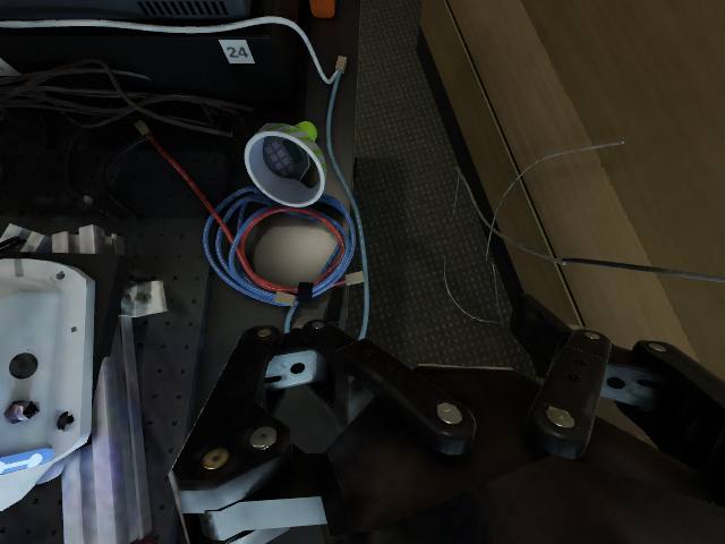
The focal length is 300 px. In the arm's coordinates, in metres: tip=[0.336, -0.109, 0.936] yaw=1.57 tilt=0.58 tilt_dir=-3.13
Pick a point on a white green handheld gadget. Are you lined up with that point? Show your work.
White green handheld gadget: pixel (266, 158)
Spot straight below the gripper: (376, 334)
Offset right in the picture ≈ -0.154 m
Offset up in the picture ≈ 0.177 m
Picture right, in the arm's axes = (cos(yaw), sin(yaw)) = (cos(1.57), sin(1.57)) = (0.001, 1.000)
Picture up, in the arm's axes = (-sin(yaw), cos(yaw)) = (-1.000, 0.001)
Move = offset right × picture right + offset up × picture up = -0.154 × (0.001, 1.000) + 0.177 × (-1.000, 0.001) = (-0.177, -0.154) m
New position = tip + move = (0.336, -0.109) + (-0.177, -0.154) = (0.159, -0.263) m
Distance to move = √((-0.177)² + (-0.154)²) = 0.235 m
Lined up (within 0.02 m)? 0.235 ≥ 0.02, so no
